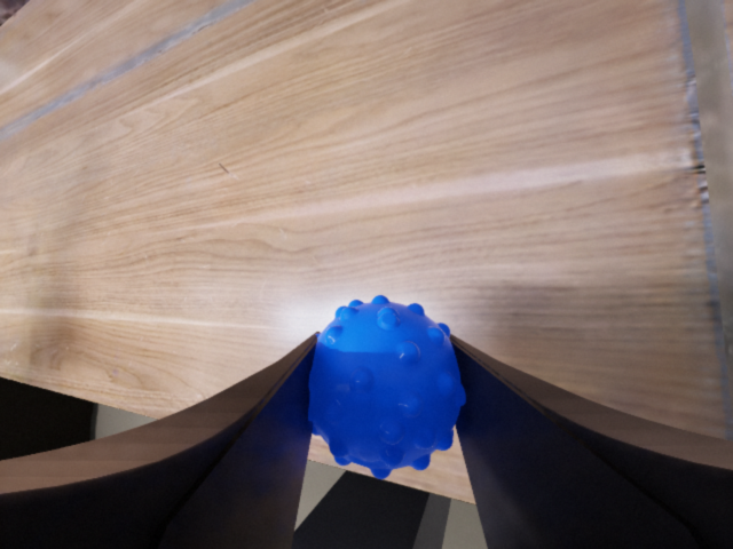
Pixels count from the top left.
the blue spiky ball seen at (377,350) camera distance: 0.087 meters
the point at (471,399) / the blue spiky ball seen at (377,350) distance: 0.032 meters
distance camera to the point at (152,52): 0.389 meters
farther of the point at (364,500) and the point at (20,267): the point at (20,267)
the point at (471,399) z-depth: 0.087 meters
which farther the point at (225,87) or the point at (99,45): the point at (99,45)
the point at (411,311) depth estimate: 0.102 meters
